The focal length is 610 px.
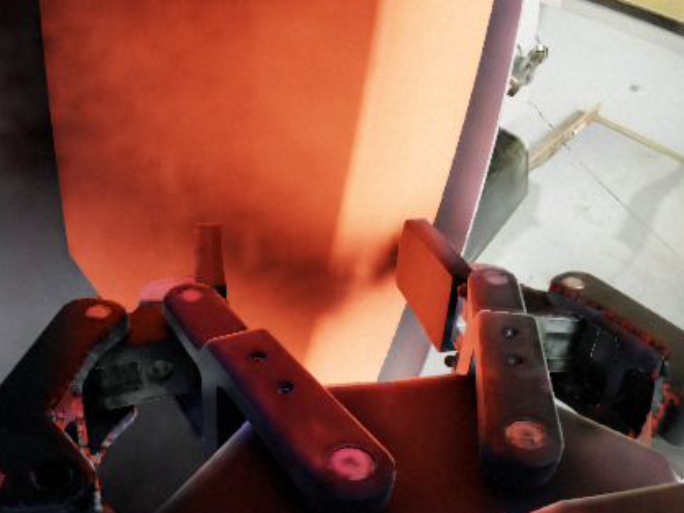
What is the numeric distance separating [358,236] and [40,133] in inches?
8.79

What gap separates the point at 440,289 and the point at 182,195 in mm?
102

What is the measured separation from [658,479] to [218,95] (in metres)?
0.145

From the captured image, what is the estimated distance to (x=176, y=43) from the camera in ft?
0.568

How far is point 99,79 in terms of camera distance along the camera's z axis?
0.226 m

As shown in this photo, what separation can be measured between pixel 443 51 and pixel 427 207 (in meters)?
0.052

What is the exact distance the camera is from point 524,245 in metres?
1.593

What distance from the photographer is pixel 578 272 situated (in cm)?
13.9

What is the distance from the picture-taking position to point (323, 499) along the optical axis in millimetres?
73

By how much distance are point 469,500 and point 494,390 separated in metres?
0.019

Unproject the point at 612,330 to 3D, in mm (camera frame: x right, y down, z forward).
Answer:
(58, 17, 122)

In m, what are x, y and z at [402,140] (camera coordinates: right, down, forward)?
(0.015, -0.028, 0.146)

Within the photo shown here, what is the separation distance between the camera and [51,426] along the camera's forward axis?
0.080 metres

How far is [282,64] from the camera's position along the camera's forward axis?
14.2cm

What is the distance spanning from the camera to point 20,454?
2.90 inches

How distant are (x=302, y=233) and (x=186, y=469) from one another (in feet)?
0.982

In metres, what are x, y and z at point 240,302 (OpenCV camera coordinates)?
(-0.034, 0.016, 0.203)

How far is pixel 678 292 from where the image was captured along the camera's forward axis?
4.832 ft
